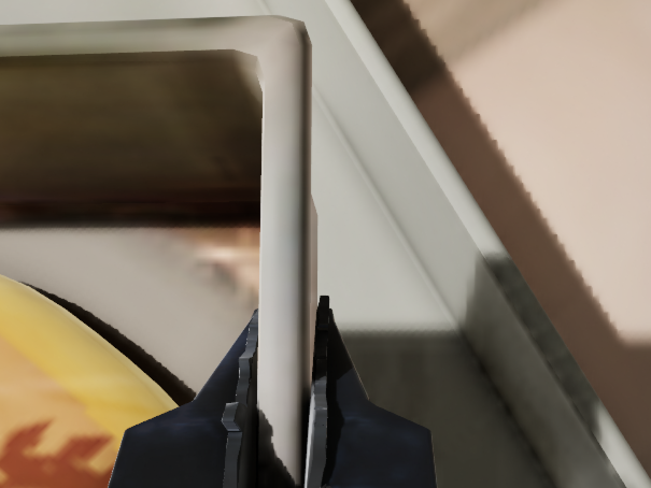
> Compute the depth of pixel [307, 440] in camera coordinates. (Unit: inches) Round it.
Roughly 4 in.
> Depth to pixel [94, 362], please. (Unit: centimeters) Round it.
15 cm or so.
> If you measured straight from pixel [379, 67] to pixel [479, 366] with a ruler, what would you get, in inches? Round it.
Around 3 in, point to point.
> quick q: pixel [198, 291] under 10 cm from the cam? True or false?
false
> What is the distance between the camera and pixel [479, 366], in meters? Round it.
Close to 0.25 m.
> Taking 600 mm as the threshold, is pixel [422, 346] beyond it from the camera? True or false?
false
